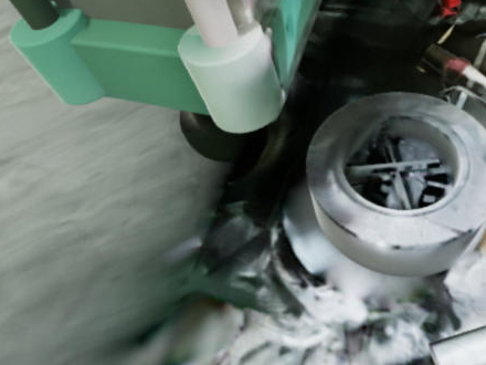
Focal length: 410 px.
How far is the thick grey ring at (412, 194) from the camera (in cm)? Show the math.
Real size ≈ 42.3 cm
Edge pixels: (399, 91), (416, 276)
Size in pixels = sqrt((416 - 399)^2 + (276 - 91)^2) = 186 px
Distance = focal length * real size / size in pixels = 410 * 42.3 / 186 = 93.2 cm
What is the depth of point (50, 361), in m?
0.899
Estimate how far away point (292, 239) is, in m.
0.971
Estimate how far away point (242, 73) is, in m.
0.642
